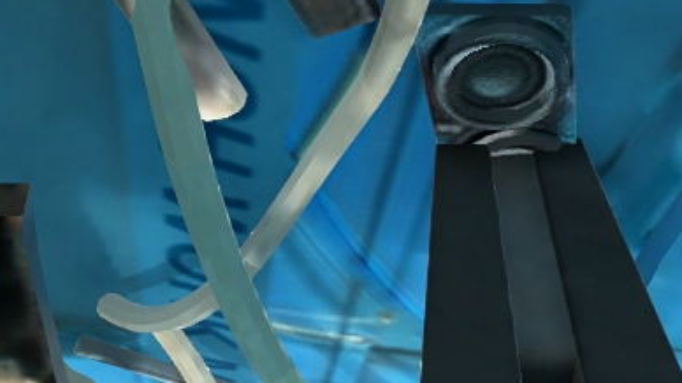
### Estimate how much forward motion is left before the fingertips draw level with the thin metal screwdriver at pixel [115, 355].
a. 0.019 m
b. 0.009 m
a. 0.019 m

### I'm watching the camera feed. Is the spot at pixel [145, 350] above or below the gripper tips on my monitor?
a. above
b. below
b. below

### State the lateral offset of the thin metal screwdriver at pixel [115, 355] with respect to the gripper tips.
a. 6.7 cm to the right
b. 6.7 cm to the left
b. 6.7 cm to the left

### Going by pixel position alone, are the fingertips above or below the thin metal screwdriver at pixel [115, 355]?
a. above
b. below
a. above

